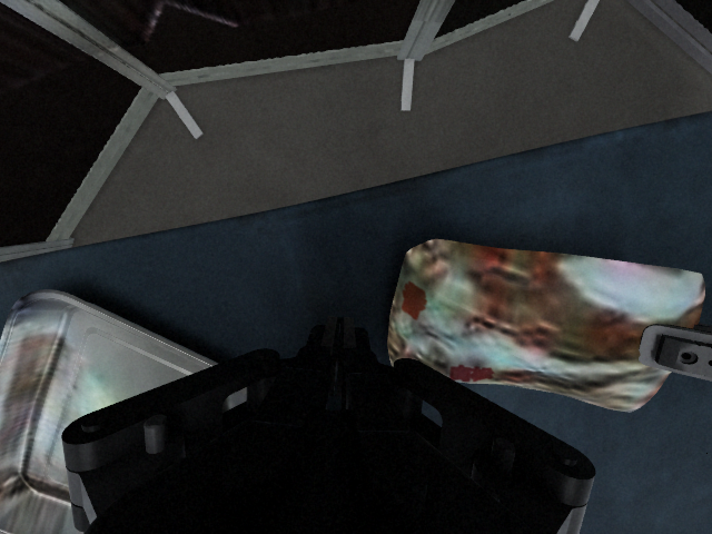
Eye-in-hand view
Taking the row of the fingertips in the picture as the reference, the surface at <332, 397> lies below it.
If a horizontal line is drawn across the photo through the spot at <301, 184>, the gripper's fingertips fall below it.
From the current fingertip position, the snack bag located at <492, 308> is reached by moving 8.3 centimetres to the right, 1.2 centimetres up and 1.5 centimetres forward.
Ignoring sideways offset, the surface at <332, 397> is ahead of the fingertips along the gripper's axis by 5.9 centimetres.
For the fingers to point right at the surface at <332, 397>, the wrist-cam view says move down.
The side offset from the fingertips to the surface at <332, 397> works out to 0.8 centimetres to the left.
